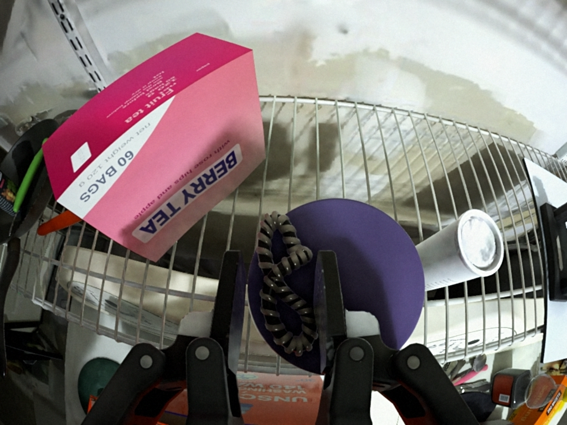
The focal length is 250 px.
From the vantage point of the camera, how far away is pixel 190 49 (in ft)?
0.45

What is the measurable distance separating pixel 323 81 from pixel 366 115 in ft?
0.30

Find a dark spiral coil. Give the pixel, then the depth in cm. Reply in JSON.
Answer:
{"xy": [269, 279], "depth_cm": 9.9}

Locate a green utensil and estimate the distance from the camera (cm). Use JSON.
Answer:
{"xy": [31, 171], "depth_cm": 21.2}

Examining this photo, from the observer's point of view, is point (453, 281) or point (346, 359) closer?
point (346, 359)

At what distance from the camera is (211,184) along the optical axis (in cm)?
18.9

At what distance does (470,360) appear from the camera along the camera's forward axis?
401 millimetres

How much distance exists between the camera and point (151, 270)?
14.38 inches

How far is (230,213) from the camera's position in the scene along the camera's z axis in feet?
2.39

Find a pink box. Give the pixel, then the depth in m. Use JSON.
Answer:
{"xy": [180, 151], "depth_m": 0.141}

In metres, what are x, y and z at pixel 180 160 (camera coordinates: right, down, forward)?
(-0.065, -0.033, 0.146)

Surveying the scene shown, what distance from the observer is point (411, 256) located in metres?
0.11

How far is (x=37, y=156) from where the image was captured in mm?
223

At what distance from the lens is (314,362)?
0.315 ft

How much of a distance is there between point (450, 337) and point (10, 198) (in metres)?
0.71

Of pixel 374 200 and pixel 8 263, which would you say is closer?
pixel 8 263

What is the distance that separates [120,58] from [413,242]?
1003 mm

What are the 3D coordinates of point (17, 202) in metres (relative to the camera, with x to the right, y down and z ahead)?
(-0.353, -0.013, 0.190)

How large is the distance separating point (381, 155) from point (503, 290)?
3.032 feet

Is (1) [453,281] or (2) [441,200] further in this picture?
(2) [441,200]
